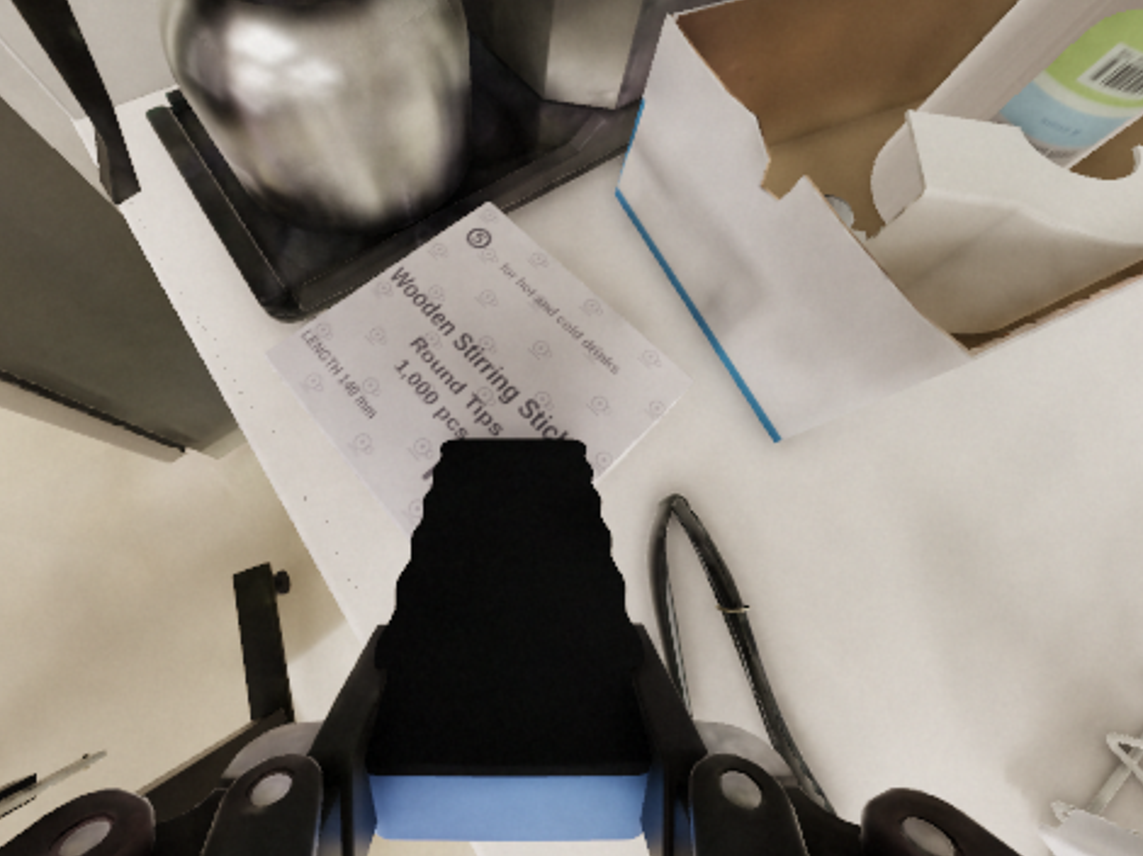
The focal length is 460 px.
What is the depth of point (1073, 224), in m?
0.225
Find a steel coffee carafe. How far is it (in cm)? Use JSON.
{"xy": [312, 71], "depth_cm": 21.1}
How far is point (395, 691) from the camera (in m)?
0.081
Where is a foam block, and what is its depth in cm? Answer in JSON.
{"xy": [499, 633], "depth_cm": 9.2}
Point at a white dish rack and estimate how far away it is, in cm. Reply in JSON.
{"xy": [1093, 842], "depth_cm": 17.0}
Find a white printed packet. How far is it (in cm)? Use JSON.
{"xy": [485, 348], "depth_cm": 21.7}
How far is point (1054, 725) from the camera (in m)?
0.224
